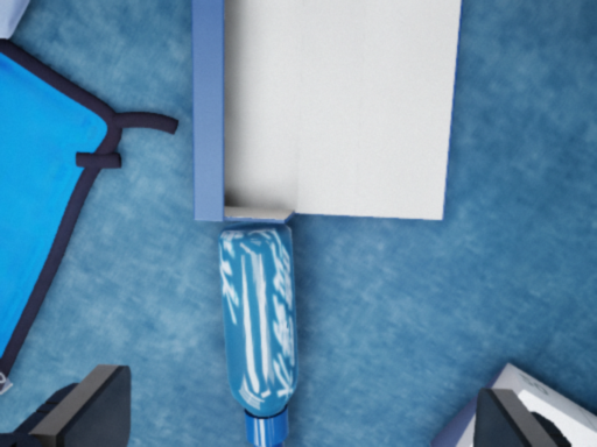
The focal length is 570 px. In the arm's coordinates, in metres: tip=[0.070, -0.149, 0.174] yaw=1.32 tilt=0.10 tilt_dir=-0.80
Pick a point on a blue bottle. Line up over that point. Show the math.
Blue bottle: at (267, 309)
Spot straight below the gripper: (329, 229)
Error right in the picture ~ -0.030 m
Error up in the picture ~ -0.038 m
Picture right, in the arm's axes = (cos(yaw), sin(yaw)) = (cos(1.32), sin(1.32)) = (0.248, 0.969)
Picture up, in the arm's axes = (-sin(yaw), cos(yaw)) = (-0.969, 0.248)
Move = error right * picture right + error up * picture up = -0.030 * (0.248, 0.969) + (-0.038) * (-0.969, 0.248) = (0.029, -0.038) m
New position = tip + move = (0.070, -0.149) + (0.029, -0.038) = (0.099, -0.187) m
Distance to move = sqrt(0.029**2 + (-0.038)**2) = 0.048 m
Already lined up (within 0.02 m)? 0.048 >= 0.02, so no
